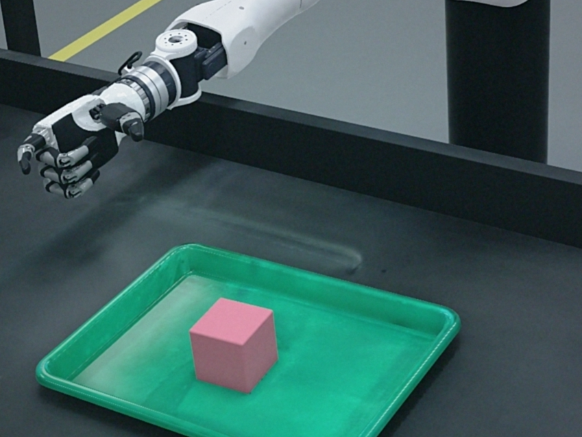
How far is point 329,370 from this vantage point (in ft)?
4.069

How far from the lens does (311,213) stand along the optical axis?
1.500m

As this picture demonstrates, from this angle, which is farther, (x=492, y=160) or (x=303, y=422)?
(x=492, y=160)

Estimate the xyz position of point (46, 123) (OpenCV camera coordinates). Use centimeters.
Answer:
(-25.5, -10.0, 135.8)

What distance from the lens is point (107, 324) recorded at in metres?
1.309

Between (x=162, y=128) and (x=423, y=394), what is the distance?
2.013ft

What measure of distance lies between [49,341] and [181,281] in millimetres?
157

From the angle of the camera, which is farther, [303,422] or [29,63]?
[29,63]

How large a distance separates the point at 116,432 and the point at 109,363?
103 mm

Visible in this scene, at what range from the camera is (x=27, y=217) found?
1.548 m

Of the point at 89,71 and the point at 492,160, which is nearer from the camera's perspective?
the point at 492,160

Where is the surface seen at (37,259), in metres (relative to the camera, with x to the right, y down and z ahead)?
(-0.286, 0.046, 1.464)

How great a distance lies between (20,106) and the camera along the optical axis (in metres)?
1.811

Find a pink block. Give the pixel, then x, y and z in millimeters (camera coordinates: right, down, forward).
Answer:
(239, 364), at (-48, 135, 1204)

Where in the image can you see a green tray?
(378,338)

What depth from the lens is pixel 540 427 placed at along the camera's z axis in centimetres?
115.1

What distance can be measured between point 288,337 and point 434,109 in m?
1.972

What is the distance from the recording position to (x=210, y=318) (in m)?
1.228

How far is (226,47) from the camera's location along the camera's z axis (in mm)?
1520
